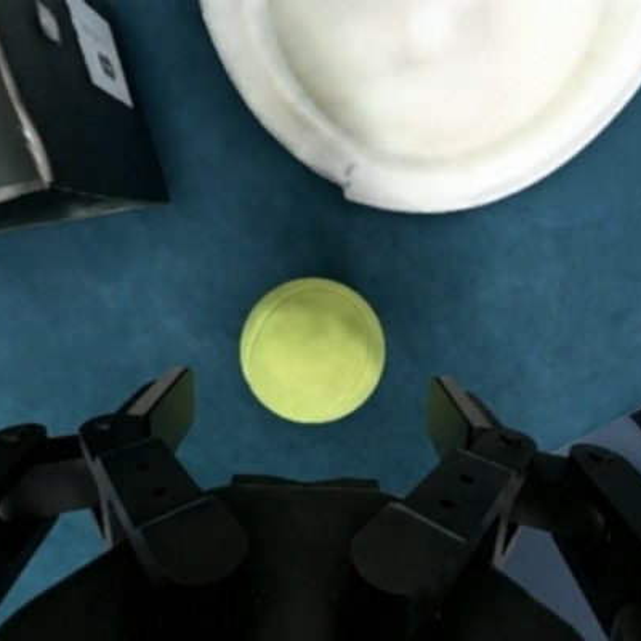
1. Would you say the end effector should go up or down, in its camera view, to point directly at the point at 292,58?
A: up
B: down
A
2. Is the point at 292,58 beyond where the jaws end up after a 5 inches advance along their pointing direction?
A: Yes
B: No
B
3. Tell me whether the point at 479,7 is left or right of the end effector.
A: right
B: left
A
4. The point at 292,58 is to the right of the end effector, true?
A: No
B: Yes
A
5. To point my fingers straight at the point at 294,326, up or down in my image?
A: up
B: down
A
